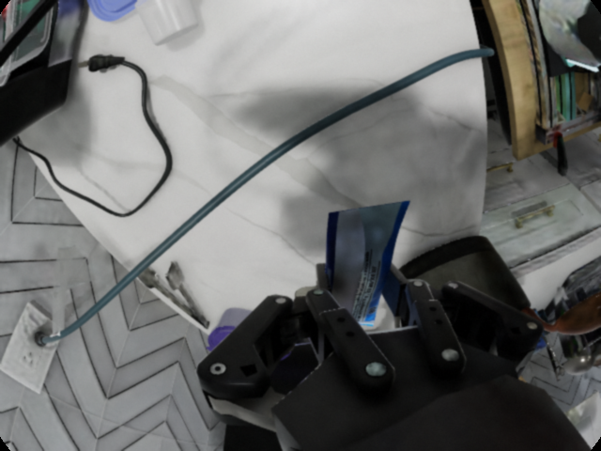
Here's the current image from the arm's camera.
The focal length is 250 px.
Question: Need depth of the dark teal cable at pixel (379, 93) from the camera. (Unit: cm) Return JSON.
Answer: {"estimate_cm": 17.8}

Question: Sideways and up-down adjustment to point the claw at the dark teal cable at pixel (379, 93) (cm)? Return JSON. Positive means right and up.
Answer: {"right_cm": 2.9, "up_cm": 13.1}

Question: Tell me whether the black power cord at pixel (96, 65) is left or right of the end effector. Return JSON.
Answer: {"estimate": "left"}

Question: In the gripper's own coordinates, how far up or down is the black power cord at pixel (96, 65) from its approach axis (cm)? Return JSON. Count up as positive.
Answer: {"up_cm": 19.3}

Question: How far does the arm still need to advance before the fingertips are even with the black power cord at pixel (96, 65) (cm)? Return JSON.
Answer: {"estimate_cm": 5.0}

